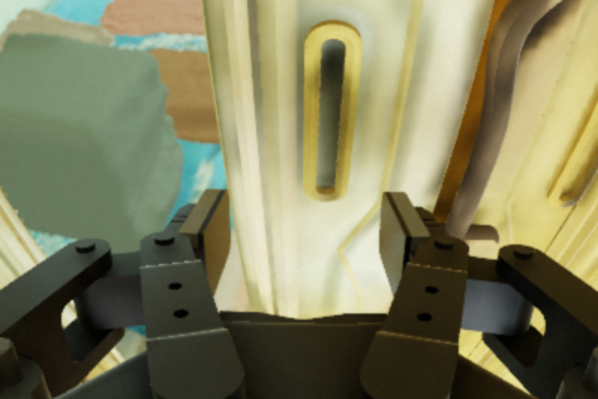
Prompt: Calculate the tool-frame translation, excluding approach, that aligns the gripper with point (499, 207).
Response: 3.5 inches to the right, then 0.7 inches down

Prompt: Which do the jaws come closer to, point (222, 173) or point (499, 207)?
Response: point (222, 173)

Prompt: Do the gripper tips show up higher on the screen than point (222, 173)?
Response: no

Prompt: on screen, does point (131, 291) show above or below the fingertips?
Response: below

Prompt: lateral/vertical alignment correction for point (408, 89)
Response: 1.4 inches to the right, then 1.5 inches up

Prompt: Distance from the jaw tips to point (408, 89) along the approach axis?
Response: 1.0 inches

